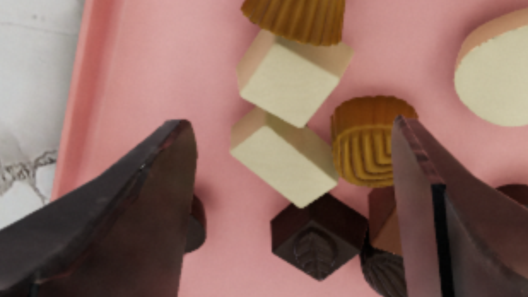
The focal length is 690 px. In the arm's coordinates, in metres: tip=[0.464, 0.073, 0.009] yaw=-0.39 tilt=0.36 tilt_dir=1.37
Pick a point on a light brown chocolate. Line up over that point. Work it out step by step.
Light brown chocolate: at (291, 5)
Spot straight below the gripper: (310, 14)
Gap right in the picture ≈ -0.004 m
Gap up in the picture ≈ 0.002 m
Picture right, in the arm's axes = (cos(yaw), sin(yaw)) = (cos(-0.39), sin(-0.39)) = (0.925, -0.380)
Picture up, in the arm's axes = (-sin(yaw), cos(yaw)) = (0.380, 0.925)
Move = gap right · picture right + gap up · picture up = -0.004 · (0.925, -0.380) + 0.002 · (0.380, 0.925) = (-0.003, 0.003) m
New position = tip + move = (0.464, 0.073) + (-0.003, 0.003) = (0.461, 0.076) m
Length of the move = √((-0.003)² + 0.003²) = 0.004 m
Lined up before moving (within 0.02 m)? 0.004 < 0.02, so yes
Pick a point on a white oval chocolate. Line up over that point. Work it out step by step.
White oval chocolate: at (494, 84)
Spot straight below the gripper: (310, 14)
Gap right in the picture ≈ 0.052 m
Gap up in the picture ≈ -0.026 m
Picture right, in the arm's axes = (cos(yaw), sin(yaw)) = (cos(-0.39), sin(-0.39)) = (0.925, -0.380)
Picture up, in the arm's axes = (-sin(yaw), cos(yaw)) = (0.380, 0.925)
Move = gap right · picture right + gap up · picture up = 0.052 · (0.925, -0.380) + (-0.026) · (0.380, 0.925) = (0.038, -0.044) m
New position = tip + move = (0.464, 0.073) + (0.038, -0.044) = (0.502, 0.029) m
Length of the move = √(0.038² + (-0.044)²) = 0.058 m
Lined up before moving (within 0.02 m)? 0.058 ≥ 0.02, so no
